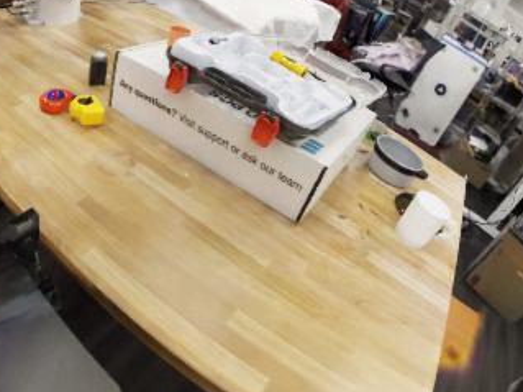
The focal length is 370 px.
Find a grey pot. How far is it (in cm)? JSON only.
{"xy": [392, 153], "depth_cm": 86.1}
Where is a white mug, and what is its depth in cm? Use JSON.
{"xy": [418, 212], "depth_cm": 62.5}
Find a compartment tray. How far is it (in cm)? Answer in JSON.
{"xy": [251, 59], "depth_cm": 58.7}
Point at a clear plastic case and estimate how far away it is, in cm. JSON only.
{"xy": [312, 58], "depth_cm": 82.4}
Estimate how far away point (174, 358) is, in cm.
35.5
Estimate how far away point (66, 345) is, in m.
0.239
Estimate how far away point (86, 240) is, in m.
0.393
